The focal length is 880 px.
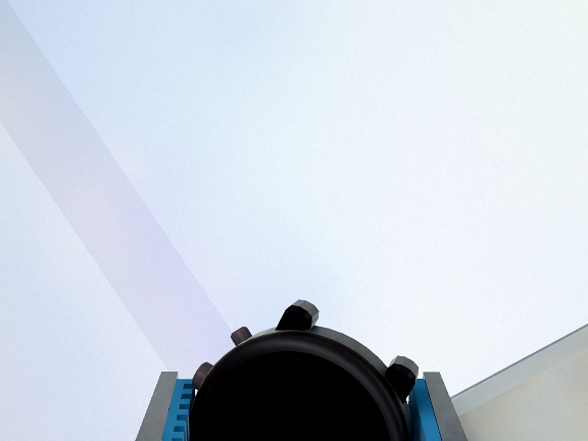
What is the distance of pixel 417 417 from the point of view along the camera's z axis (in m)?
0.176

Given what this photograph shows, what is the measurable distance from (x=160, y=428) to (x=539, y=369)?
10.5cm

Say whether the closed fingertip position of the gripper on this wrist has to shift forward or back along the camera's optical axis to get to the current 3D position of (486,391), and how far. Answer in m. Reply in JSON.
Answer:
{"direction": "forward", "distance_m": 0.036}

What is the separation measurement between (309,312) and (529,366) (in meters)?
0.081

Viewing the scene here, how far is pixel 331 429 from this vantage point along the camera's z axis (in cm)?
16.7

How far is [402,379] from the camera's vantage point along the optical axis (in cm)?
16.9

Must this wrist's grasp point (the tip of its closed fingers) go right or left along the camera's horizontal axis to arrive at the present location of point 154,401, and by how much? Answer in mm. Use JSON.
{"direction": "left", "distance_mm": 29}

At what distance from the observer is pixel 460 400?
0.228 meters

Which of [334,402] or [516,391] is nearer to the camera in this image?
[334,402]

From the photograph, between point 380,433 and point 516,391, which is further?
point 516,391

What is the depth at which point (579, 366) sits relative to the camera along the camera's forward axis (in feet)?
0.729

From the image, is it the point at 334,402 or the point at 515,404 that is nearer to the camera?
the point at 334,402

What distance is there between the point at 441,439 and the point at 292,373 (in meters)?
0.031

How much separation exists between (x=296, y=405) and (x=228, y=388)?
0.014 metres

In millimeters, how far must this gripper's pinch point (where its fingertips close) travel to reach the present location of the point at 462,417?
55

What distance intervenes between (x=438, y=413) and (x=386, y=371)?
0.014 metres

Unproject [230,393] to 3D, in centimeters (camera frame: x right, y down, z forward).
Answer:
(-1.3, 3.4, 17.2)

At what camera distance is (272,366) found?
0.169 metres

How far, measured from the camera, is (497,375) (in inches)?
9.13

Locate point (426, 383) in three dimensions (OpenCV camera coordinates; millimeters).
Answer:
(28, 34, 183)

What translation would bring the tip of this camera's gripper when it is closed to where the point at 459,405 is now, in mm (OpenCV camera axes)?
(42, 7, 37)

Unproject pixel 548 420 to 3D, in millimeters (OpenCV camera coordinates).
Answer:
(64, 50, 221)

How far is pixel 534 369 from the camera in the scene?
22.5 centimetres

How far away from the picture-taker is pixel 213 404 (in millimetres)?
173
